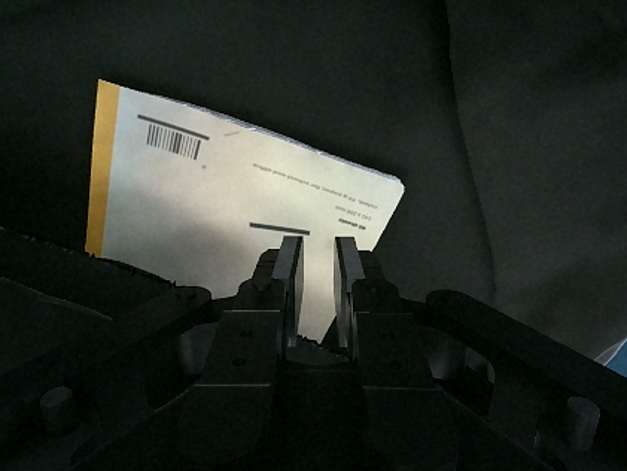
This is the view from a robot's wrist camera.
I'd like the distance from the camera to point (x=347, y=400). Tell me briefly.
80 mm from the camera.
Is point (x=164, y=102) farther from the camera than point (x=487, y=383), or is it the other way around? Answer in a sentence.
It's point (x=164, y=102).
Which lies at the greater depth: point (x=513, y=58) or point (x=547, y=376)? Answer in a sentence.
That's point (x=513, y=58).
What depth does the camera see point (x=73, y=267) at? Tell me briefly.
About 187 mm from the camera.
